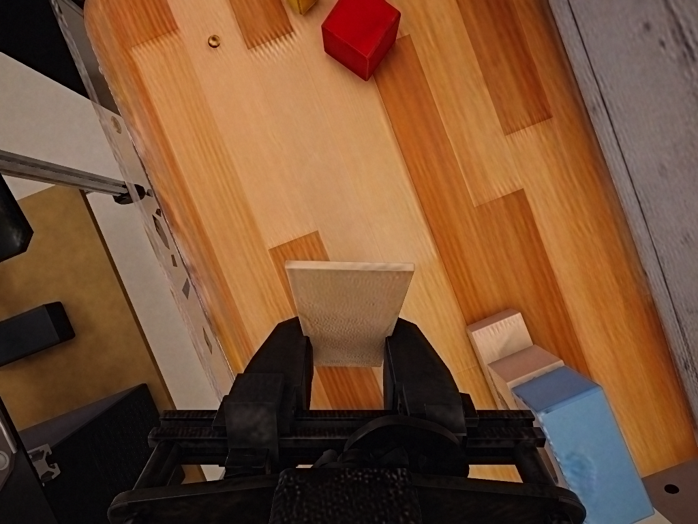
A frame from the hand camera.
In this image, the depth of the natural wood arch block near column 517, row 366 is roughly 21 centimetres.
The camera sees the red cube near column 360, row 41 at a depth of 20 centimetres.
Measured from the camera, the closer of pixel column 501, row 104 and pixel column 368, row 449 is pixel column 368, row 449.
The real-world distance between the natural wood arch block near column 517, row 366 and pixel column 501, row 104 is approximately 15 centimetres.
